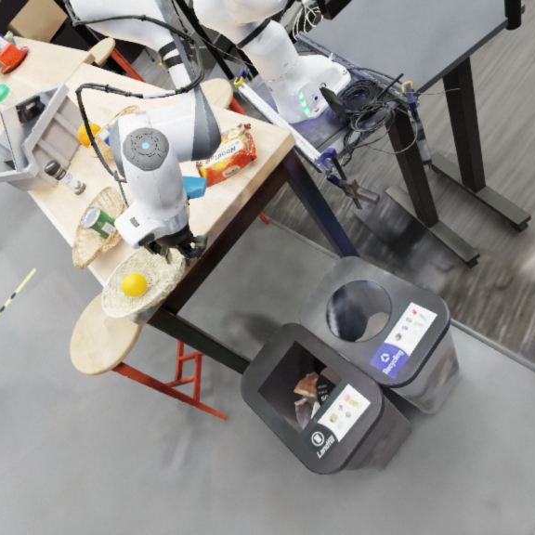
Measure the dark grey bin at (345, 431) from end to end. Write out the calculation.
Actual size ≈ 40.0 cm
Edge pixels: (254, 358), (363, 442)
Size in pixels = √((363 − 254)² + (442 − 358)²) = 138 px
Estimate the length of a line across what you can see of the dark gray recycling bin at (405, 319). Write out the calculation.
Actual size ≈ 28.3 cm
Edge pixels: (361, 370), (417, 285)
Size in pixels = √((417 − 361)² + (370 − 285)²) = 102 px
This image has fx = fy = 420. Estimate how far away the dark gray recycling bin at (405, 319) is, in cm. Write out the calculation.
Depth = focal length × actual size ÷ size in pixels = 420 × 28.3 ÷ 102 = 116.5 cm
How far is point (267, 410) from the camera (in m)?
1.203
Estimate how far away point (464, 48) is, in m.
1.019
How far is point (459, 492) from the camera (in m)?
1.344
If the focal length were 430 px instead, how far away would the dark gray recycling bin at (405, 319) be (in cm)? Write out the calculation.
Depth = focal length × actual size ÷ size in pixels = 430 × 28.3 ÷ 102 = 119.3 cm
